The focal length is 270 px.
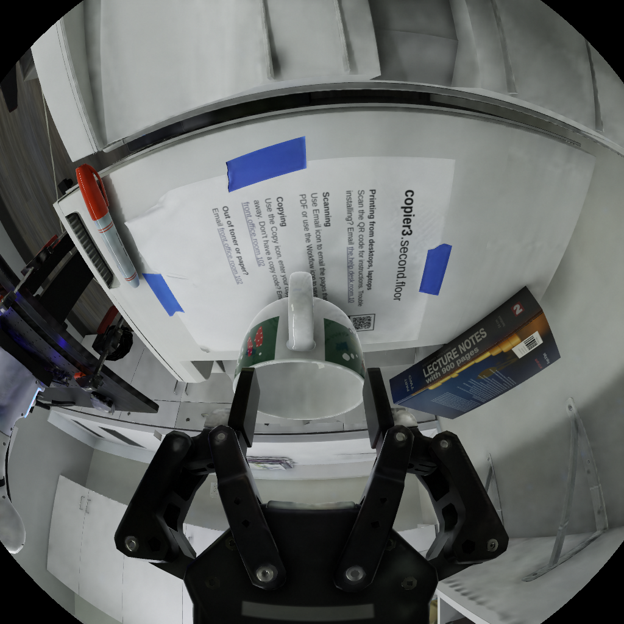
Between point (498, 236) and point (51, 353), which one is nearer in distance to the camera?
point (498, 236)

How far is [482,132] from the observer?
0.138m

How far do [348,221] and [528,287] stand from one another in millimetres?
239

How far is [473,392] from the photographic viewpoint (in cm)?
35.2

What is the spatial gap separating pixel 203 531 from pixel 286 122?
169.2 cm

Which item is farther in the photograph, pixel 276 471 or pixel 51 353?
pixel 276 471

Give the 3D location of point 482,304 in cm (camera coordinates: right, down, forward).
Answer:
(20.0, -0.9, 27.0)

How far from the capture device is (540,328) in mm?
240

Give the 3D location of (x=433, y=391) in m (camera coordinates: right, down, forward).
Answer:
(0.172, 0.112, 0.338)

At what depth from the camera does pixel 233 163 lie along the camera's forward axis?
0.545ft

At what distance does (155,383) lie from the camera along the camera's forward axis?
1.418 m

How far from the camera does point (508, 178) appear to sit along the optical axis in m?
0.161

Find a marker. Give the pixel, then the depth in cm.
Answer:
(104, 227), 17.5 cm

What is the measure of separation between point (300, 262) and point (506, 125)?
21.3 centimetres

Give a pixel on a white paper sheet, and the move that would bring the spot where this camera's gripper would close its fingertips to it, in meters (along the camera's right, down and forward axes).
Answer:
[241, 250], offset (-0.061, -0.087, 0.079)

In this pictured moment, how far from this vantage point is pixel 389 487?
0.242 ft

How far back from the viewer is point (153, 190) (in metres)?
0.176

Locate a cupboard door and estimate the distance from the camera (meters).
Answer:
[119,509], 1.060 meters

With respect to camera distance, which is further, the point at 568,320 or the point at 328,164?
the point at 568,320

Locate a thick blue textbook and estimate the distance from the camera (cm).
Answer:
(519,341), 25.8 cm

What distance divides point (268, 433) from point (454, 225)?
1.222 metres
